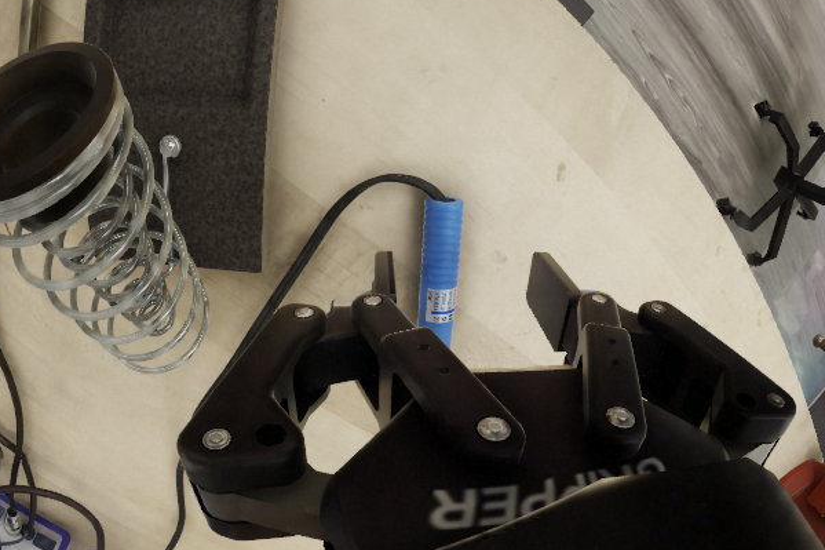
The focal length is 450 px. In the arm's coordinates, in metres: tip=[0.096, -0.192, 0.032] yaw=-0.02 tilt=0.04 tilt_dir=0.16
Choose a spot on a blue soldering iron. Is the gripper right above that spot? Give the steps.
Blue soldering iron: at (434, 316)
Spot straight below the gripper: (452, 254)
Error right in the picture ≈ -0.006 m
Error up in the picture ≈ -0.028 m
Picture right, in the arm's axes = (cos(yaw), sin(yaw)) = (cos(-0.02), sin(-0.02)) = (1.000, -0.020)
Picture up, in the arm's axes = (-sin(yaw), cos(yaw)) = (0.020, 1.000)
Move = error right · picture right + error up · picture up = -0.006 · (1.000, -0.020) + (-0.028) · (0.020, 1.000) = (-0.007, -0.028) m
New position = tip + move = (0.096, -0.192) + (-0.007, -0.028) = (0.089, -0.220) m
Length of the move = √((-0.007)² + (-0.028)²) = 0.029 m
Lined up (within 0.02 m)? 0.029 ≥ 0.02, so no
